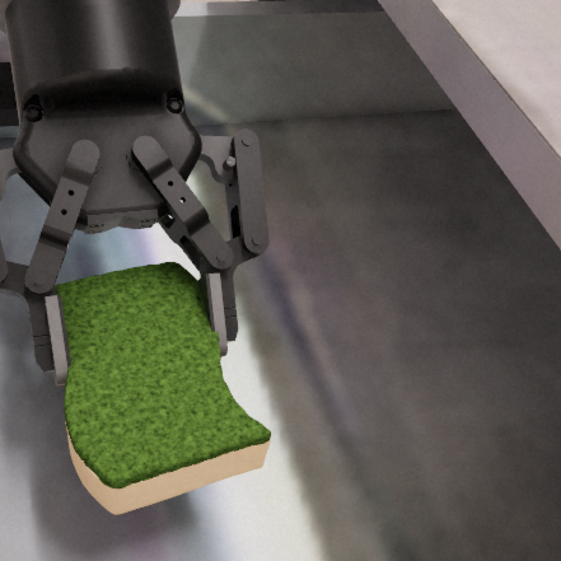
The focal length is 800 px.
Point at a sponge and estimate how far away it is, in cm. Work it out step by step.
Position in the image: (144, 414)
Edge pixels: (63, 408), (221, 355)
Apparent size = sqrt((221 - 63)^2 + (408 - 355)^2) = 167 px
Physical size ≈ 7.0 cm
Distance from the camera = focal length * physical size / apparent size = 800 * 7.0 / 167 = 33.5 cm
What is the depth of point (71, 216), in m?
0.34
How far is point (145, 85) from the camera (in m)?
0.35
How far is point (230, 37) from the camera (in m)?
0.56
